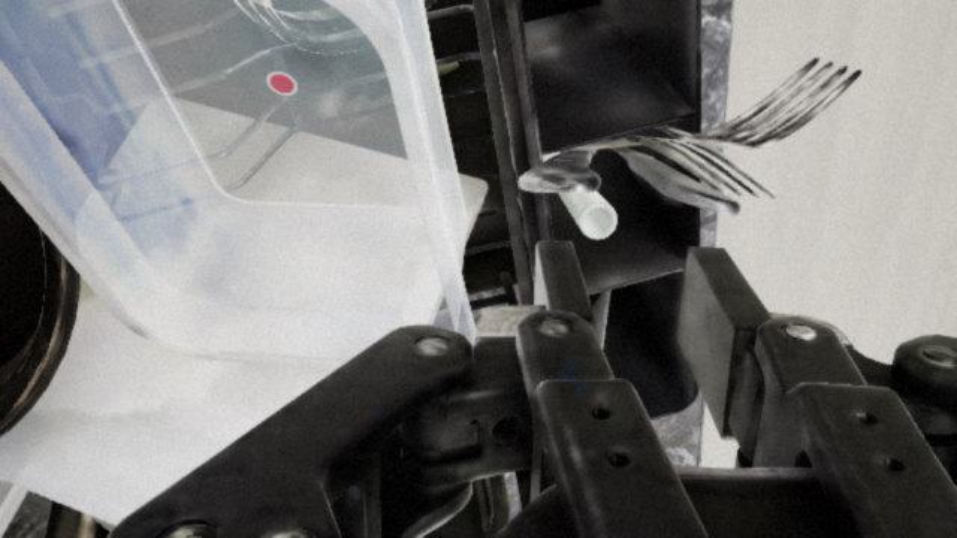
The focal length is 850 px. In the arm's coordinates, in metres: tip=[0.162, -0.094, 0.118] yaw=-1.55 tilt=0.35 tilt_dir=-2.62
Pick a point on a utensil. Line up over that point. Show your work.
Utensil: pixel (564, 174)
Where the gripper would land: (506, 14)
Error right in the picture ≈ -0.001 m
Error up in the picture ≈ -0.005 m
Picture right, in the arm's axes = (cos(yaw), sin(yaw)) = (cos(-1.55), sin(-1.55)) = (0.021, -1.000)
Picture up, in the arm's axes = (-sin(yaw), cos(yaw)) = (1.000, 0.021)
Move = error right × picture right + error up × picture up = -0.001 × (0.021, -1.000) + (-0.005) × (1.000, 0.021) = (-0.005, 0.001) m
Target = tip + move = (0.162, -0.094) + (-0.005, 0.001) = (0.157, -0.093) m
Length of the move = √((-0.005)² + 0.001²) = 0.005 m
Lined up before the move (within 0.02 m)? 0.005 < 0.02, so yes
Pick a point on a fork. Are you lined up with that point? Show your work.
Fork: pixel (724, 139)
Where the gripper would land: (506, 14)
Error right in the picture ≈ 0.066 m
Error up in the picture ≈ -0.030 m
Picture right, in the arm's axes = (cos(yaw), sin(yaw)) = (cos(-1.55), sin(-1.55)) = (0.021, -1.000)
Picture up, in the arm's axes = (-sin(yaw), cos(yaw)) = (1.000, 0.021)
Move = error right × picture right + error up × picture up = 0.066 × (0.021, -1.000) + (-0.030) × (1.000, 0.021) = (-0.029, -0.067) m
Target = tip + move = (0.162, -0.094) + (-0.029, -0.067) = (0.133, -0.161) m
Length of the move = √((-0.029)² + (-0.067)²) = 0.073 m
Lined up (within 0.02 m)? 0.073 ≥ 0.02, so no
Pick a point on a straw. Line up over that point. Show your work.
Straw: pixel (594, 224)
Where the gripper would land: (506, 14)
Error right in the picture ≈ 0.009 m
Error up in the picture ≈ -0.024 m
Picture right, in the arm's axes = (cos(yaw), sin(yaw)) = (cos(-1.55), sin(-1.55)) = (0.021, -1.000)
Picture up, in the arm's axes = (-sin(yaw), cos(yaw)) = (1.000, 0.021)
Move = error right × picture right + error up × picture up = 0.009 × (0.021, -1.000) + (-0.024) × (1.000, 0.021) = (-0.024, -0.010) m
Target = tip + move = (0.162, -0.094) + (-0.024, -0.010) = (0.138, -0.104) m
Length of the move = √((-0.024)² + (-0.010)²) = 0.026 m
Lined up before the move (within 0.02 m)? 0.026 ≥ 0.02, so no
